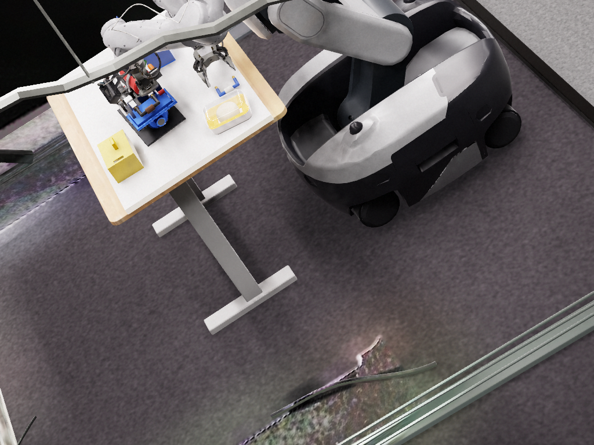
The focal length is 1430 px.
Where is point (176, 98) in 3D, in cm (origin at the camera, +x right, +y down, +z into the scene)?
(-36.3, -37.5, 432.7)

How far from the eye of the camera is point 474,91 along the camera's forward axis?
14.208 feet

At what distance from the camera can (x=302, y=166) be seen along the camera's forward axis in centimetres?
448.4

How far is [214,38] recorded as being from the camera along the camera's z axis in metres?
3.699

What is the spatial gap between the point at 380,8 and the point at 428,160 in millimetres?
484

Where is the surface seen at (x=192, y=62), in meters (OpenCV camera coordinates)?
(-0.322, -0.492, 4.416)

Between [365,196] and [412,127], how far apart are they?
0.867ft

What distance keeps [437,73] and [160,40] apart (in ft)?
6.617

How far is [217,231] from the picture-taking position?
4.364 m

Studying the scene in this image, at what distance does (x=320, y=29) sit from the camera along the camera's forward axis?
4202 mm

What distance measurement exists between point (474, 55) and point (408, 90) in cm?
23.0

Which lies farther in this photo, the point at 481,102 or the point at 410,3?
the point at 410,3

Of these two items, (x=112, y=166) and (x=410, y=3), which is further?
(x=410, y=3)

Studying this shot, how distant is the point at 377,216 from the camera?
450.8 centimetres

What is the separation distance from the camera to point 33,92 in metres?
2.534

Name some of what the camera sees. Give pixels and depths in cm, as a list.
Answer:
- guard (116, 142): 418.9 cm
- soap dish (220, 127): 410.0 cm

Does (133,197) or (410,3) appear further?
(410,3)

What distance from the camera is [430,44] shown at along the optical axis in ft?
15.364
